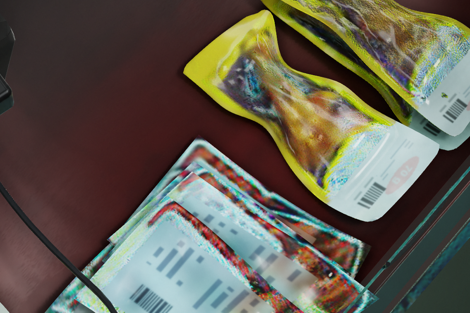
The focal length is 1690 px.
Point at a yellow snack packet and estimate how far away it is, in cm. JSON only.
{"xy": [239, 64], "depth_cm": 117.8}
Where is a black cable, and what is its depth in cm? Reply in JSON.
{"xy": [13, 205], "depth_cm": 110.9}
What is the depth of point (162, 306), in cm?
110.9
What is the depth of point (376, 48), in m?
1.164
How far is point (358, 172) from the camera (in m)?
1.160
